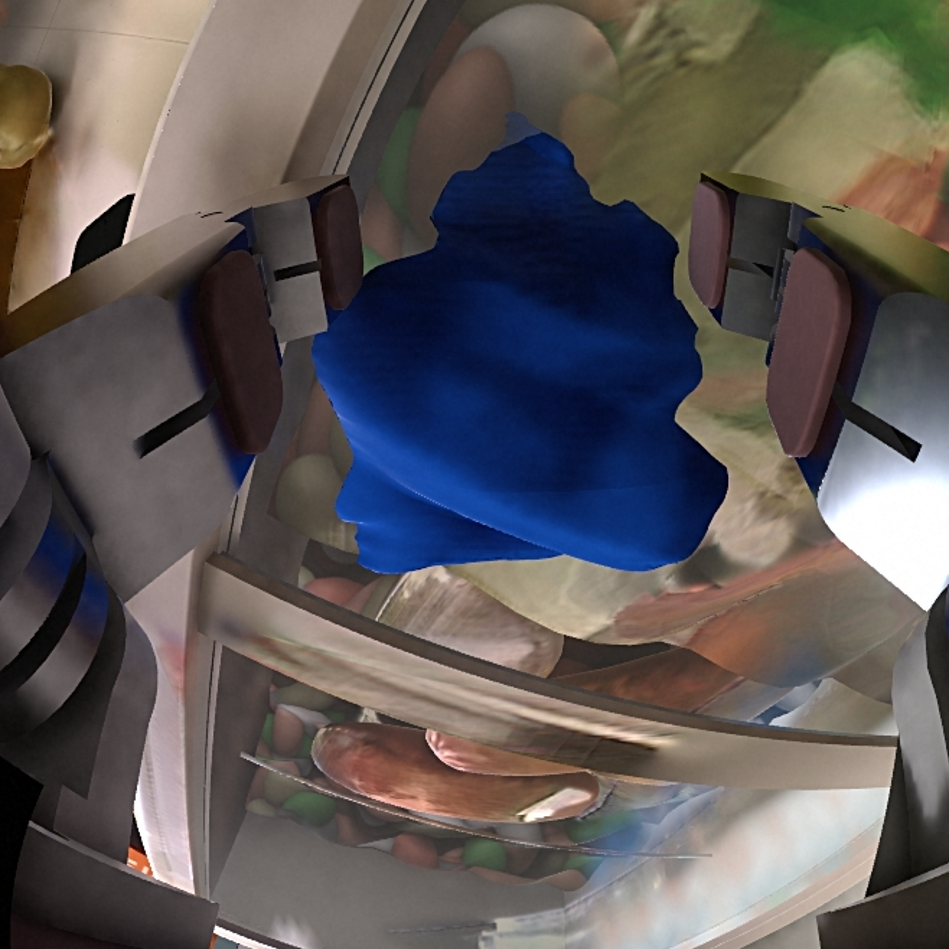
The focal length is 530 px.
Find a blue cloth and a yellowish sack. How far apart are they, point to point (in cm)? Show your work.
Blue cloth: pixel (517, 394), depth ≈ 13.7 cm
Yellowish sack: pixel (0, 90), depth ≈ 70.4 cm
Difference across the image ≈ 142.2 cm
Depth difference = 70.4 - 13.7 = 56.7 cm
Distance = √(difference across the image² + depth difference²) = √(142.2² + 56.7²) = 153.1 cm
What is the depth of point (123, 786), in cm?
3.1
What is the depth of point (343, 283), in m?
0.13
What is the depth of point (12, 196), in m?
0.94
